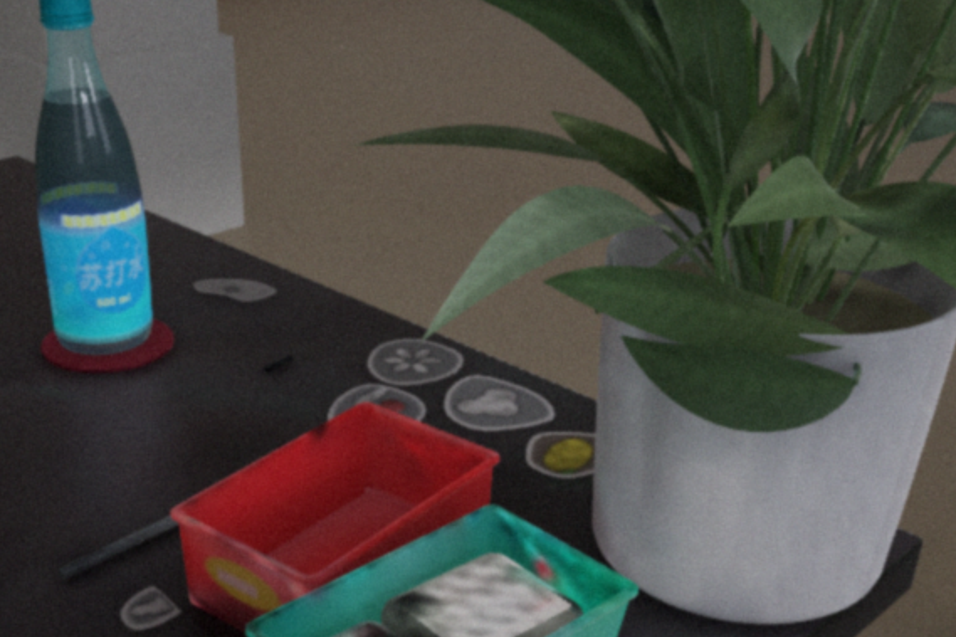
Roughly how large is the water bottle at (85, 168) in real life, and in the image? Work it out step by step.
Actual size ≈ 20.8 cm
Edge pixels: (70, 25), (106, 354)
Size in pixels = √((106 - 70)² + (354 - 25)²) = 331 px
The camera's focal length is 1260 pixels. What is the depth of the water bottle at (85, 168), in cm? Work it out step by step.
Distance from the camera = focal length · actual size / size in pixels = 1260 · 20.8 / 331 = 79.2 cm
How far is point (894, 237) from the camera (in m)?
0.450
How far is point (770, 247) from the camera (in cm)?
57.1
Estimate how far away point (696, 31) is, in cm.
57.3
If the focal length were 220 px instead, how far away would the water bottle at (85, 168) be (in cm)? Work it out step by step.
Distance from the camera = focal length · actual size / size in pixels = 220 · 20.8 / 331 = 13.8 cm
